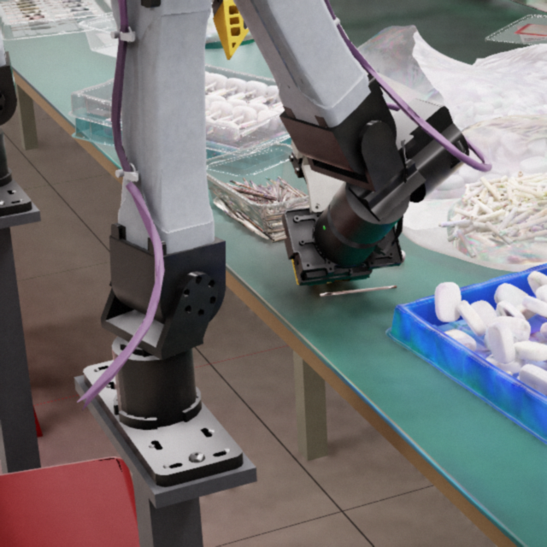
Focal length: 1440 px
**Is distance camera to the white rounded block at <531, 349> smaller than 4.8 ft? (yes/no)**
Yes

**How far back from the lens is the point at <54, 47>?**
7.5 ft

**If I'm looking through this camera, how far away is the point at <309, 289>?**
4.5 ft

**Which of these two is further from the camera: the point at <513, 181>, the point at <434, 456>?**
The point at <513, 181>

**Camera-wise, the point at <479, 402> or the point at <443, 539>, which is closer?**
The point at <479, 402>

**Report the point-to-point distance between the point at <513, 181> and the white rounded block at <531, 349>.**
1.3 ft

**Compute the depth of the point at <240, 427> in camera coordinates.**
8.7 ft

